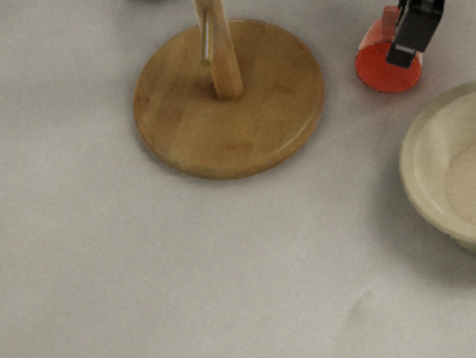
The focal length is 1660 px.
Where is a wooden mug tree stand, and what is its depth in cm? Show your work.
Pixel: (250, 118)
Opposite edges: (158, 47), (324, 99)
Apparent size = sqrt((324 - 158)^2 + (99 - 47)^2) = 174 px
True size ≈ 15.7 cm
Depth = focal length * true size / apparent size = 1660 * 15.7 / 174 = 149.8 cm
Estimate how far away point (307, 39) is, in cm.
145.4
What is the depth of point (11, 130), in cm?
142.4
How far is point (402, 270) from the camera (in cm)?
132.8
